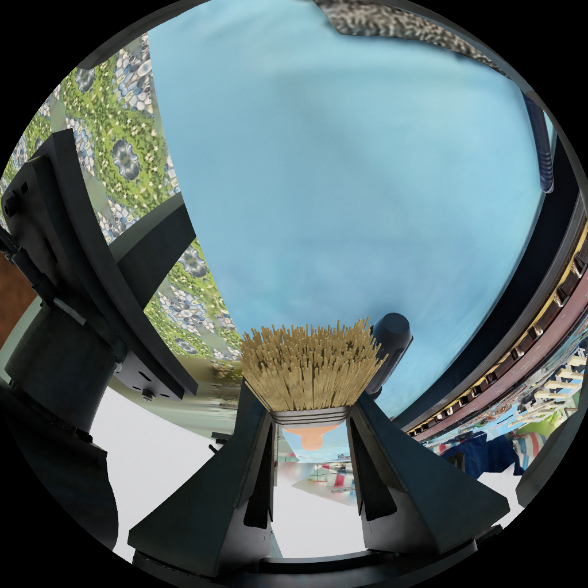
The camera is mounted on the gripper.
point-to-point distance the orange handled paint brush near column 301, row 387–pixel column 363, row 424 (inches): 1
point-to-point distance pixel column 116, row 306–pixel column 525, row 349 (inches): 14
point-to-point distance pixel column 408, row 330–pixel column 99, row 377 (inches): 6
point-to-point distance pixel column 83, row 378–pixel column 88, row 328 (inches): 1
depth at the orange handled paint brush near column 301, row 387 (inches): 2
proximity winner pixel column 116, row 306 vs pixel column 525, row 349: pixel column 116, row 306
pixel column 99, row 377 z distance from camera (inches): 3
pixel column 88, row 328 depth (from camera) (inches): 3
